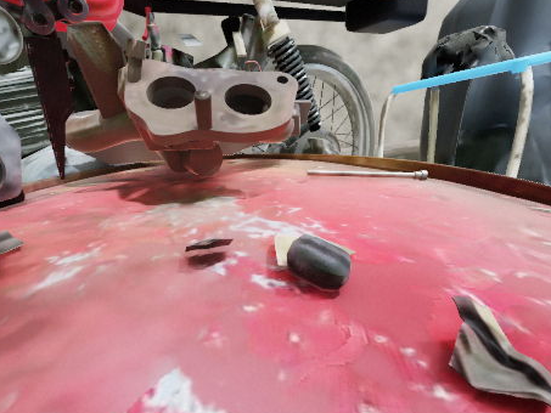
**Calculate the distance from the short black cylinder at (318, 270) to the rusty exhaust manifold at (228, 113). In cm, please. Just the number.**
15.1

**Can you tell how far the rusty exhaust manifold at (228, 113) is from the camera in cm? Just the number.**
22.5

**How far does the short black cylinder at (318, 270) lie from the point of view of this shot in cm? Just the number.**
12.2

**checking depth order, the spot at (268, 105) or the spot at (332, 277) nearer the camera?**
spot at (332, 277)

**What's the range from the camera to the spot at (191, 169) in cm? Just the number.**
31.5

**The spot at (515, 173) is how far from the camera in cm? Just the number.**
78.7

